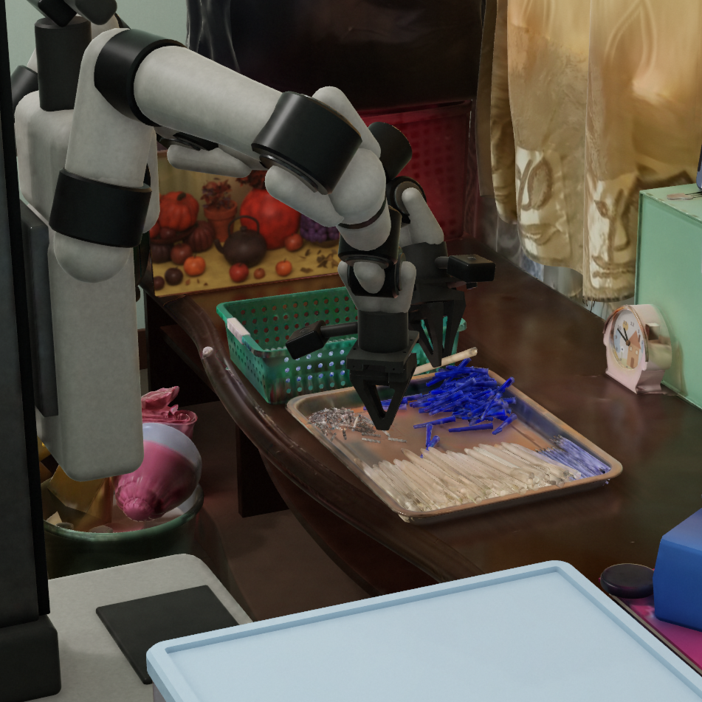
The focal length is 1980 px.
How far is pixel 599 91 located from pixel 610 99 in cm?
2.3

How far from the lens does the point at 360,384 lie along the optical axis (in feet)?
7.31

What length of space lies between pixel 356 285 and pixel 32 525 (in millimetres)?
463

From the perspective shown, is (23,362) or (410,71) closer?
(23,362)

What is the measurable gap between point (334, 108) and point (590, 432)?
0.78m

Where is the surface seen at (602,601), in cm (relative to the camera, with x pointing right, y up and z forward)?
(22.5, -22.4, 177.0)

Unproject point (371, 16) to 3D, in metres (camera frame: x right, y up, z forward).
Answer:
(0.031, 0.496, 2.940)

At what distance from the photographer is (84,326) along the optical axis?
7.020 ft

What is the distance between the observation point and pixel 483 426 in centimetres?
248.3

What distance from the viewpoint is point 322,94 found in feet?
6.06

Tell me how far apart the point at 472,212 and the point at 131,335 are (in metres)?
1.25

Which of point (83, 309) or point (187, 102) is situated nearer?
point (187, 102)

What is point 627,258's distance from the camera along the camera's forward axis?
2.71 metres

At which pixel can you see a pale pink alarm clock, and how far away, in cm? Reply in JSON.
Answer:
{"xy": [635, 325], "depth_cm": 259.8}

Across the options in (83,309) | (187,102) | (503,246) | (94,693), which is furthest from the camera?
(503,246)

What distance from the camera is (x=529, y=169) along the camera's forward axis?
294.0cm

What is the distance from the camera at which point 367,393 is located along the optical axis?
2.24 metres

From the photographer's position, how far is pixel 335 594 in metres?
2.77
